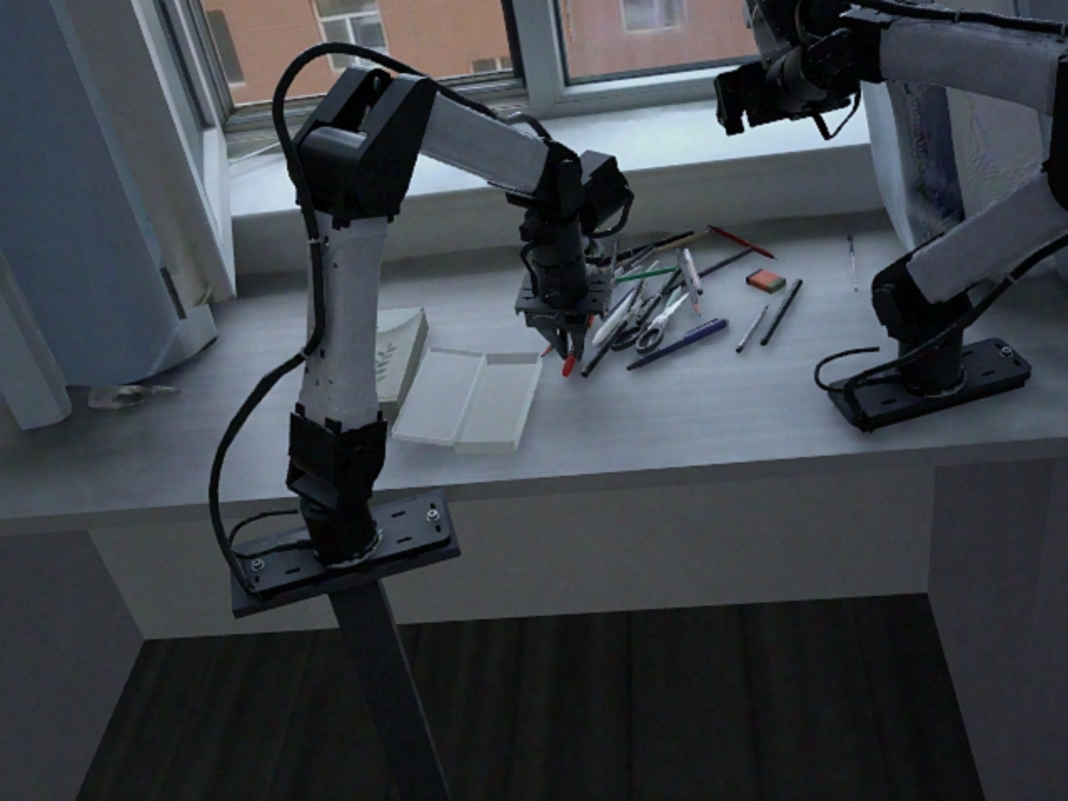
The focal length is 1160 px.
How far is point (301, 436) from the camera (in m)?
1.069
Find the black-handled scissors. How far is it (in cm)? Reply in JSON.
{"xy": [638, 339], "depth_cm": 135.2}
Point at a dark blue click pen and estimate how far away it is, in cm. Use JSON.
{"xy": [696, 336], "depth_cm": 135.0}
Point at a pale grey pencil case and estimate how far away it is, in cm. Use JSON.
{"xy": [479, 409], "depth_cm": 131.4}
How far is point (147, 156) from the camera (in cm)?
121.8
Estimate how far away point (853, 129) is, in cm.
150.0
